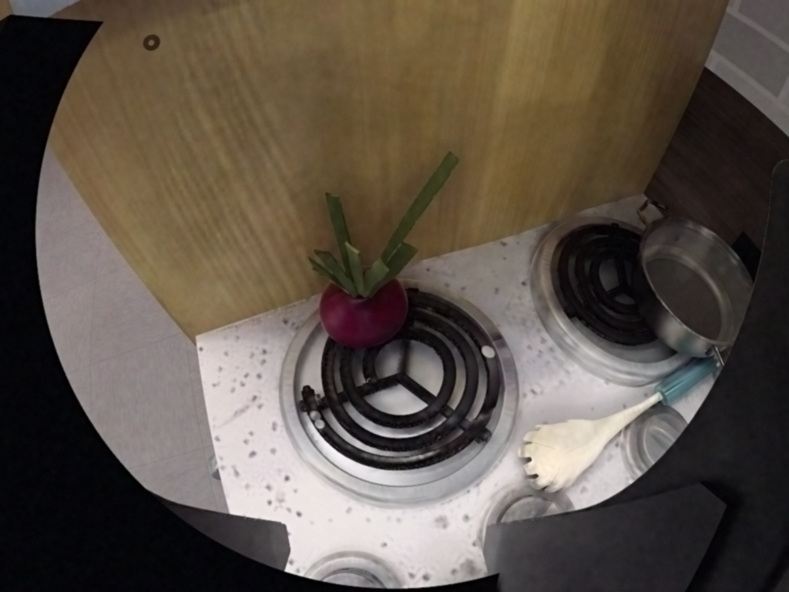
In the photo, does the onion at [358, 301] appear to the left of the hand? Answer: Yes
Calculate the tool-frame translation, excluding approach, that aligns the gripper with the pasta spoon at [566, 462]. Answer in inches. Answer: 3.4 in to the right / 0.9 in down
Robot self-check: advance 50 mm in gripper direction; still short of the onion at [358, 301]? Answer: Yes
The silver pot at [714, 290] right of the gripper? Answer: Yes
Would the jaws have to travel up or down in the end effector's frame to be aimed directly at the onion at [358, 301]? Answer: Up
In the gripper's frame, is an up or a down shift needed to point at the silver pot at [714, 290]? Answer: Up
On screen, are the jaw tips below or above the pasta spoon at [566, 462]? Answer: Below
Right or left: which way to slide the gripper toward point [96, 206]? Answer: Left
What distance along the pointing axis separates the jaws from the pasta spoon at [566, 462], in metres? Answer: Approx. 0.070 m
